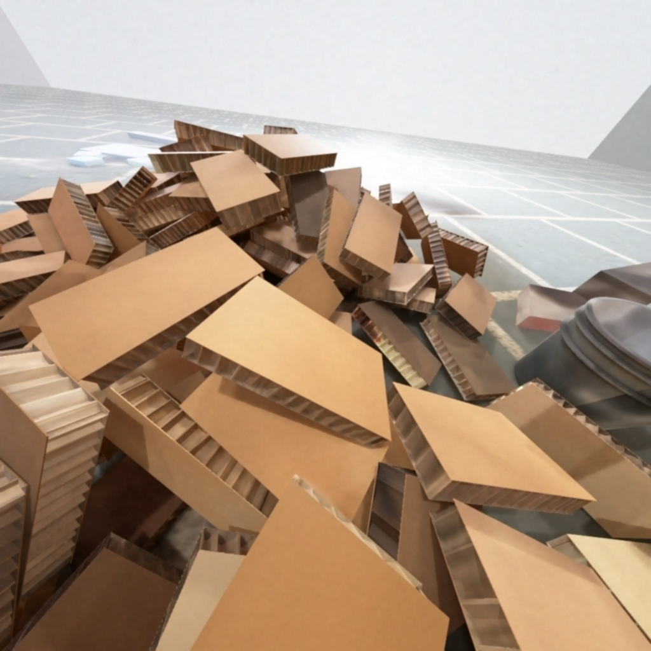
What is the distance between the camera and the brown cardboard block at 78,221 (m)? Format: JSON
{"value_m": 0.376}
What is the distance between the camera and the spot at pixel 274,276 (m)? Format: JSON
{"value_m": 0.548}
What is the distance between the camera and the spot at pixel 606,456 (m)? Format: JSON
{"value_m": 0.237}
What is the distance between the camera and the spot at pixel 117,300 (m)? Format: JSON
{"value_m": 0.178}
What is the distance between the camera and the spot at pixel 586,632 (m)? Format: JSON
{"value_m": 0.119}
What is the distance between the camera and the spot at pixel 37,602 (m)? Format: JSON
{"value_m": 0.175}
